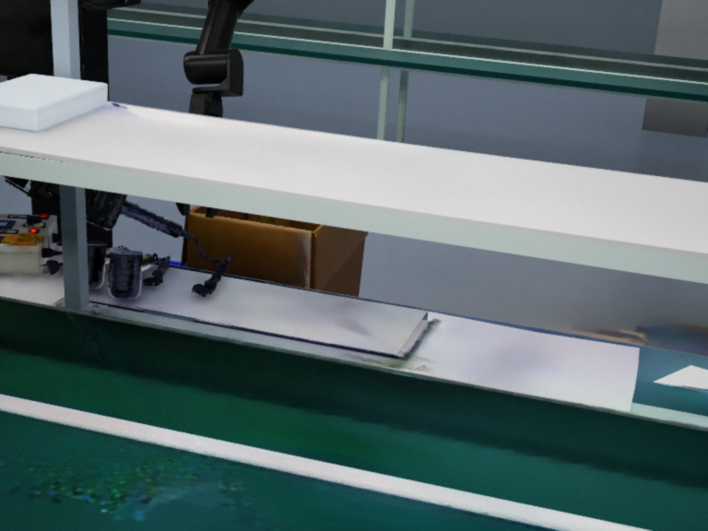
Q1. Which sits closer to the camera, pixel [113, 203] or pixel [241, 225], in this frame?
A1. I'd say pixel [113, 203].

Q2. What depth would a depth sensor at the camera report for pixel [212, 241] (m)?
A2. Roughly 2.70 m.

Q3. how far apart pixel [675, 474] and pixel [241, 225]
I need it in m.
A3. They're about 1.30 m apart.

